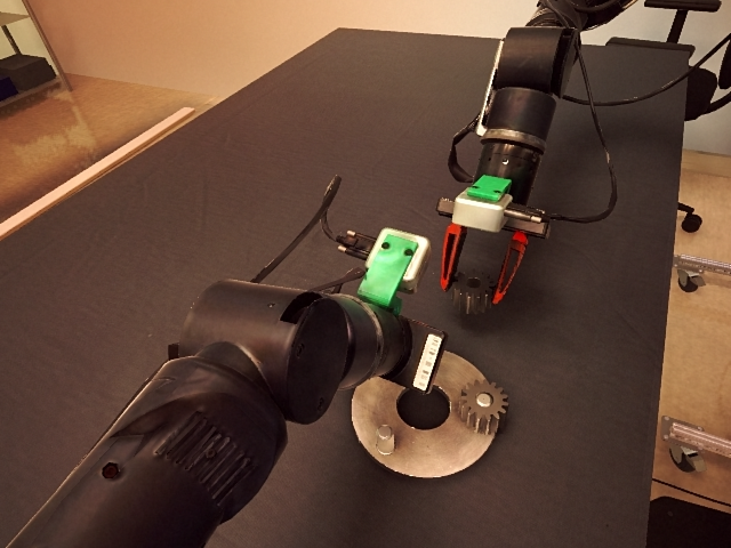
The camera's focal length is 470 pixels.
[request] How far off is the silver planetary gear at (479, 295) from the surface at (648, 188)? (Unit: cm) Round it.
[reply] 39
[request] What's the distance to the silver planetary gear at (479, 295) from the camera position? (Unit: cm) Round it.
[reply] 46
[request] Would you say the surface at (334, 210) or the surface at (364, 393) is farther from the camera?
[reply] surface at (334, 210)
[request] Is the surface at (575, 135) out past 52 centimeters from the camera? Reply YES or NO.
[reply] YES
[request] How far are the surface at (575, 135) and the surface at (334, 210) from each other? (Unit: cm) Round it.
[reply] 44
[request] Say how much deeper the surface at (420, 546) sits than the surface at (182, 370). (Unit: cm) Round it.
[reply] 18
